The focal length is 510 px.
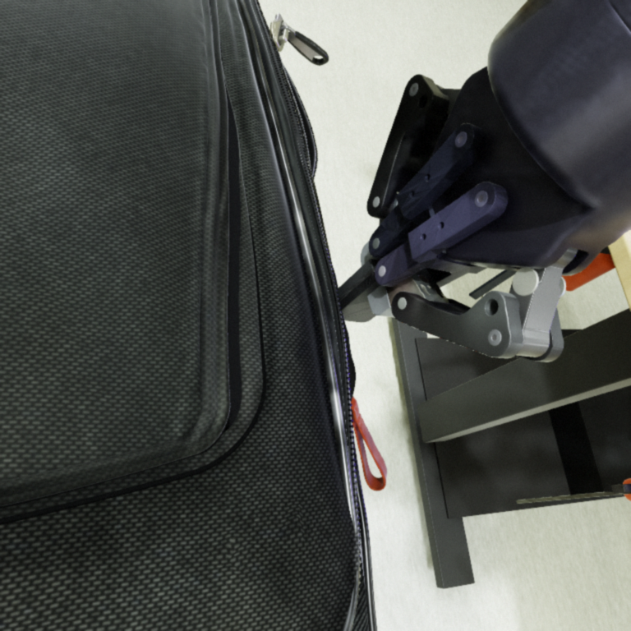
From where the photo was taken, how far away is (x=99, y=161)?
0.181 metres

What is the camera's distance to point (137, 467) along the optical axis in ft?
0.499

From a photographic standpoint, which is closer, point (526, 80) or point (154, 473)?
point (526, 80)

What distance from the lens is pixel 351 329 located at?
1215 millimetres

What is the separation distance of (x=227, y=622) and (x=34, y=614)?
53 millimetres

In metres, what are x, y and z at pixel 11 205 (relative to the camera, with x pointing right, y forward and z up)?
(-0.096, 0.163, 0.035)

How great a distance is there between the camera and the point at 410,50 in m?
1.694

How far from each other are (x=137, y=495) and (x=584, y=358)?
67.3 centimetres

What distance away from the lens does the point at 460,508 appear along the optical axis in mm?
1031

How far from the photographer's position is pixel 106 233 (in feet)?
0.559

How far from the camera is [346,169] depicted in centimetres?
140.1

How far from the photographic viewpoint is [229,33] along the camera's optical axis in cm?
29.2

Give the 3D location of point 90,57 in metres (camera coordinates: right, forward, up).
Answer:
(-0.090, 0.205, 0.103)

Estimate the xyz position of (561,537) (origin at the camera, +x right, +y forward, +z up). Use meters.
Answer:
(0.571, 1.192, -0.516)

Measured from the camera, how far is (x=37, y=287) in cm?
15.5

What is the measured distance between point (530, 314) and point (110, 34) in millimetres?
203

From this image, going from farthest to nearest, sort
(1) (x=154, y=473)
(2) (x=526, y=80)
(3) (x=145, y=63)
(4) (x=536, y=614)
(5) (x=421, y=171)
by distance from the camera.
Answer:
(4) (x=536, y=614) → (3) (x=145, y=63) → (5) (x=421, y=171) → (1) (x=154, y=473) → (2) (x=526, y=80)

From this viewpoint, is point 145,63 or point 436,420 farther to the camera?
point 436,420

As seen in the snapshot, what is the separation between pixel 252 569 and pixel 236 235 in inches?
5.01

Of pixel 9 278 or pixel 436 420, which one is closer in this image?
pixel 9 278

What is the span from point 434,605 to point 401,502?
0.665ft

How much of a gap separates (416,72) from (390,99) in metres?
0.182

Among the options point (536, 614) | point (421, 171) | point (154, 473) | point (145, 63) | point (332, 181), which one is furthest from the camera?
point (332, 181)
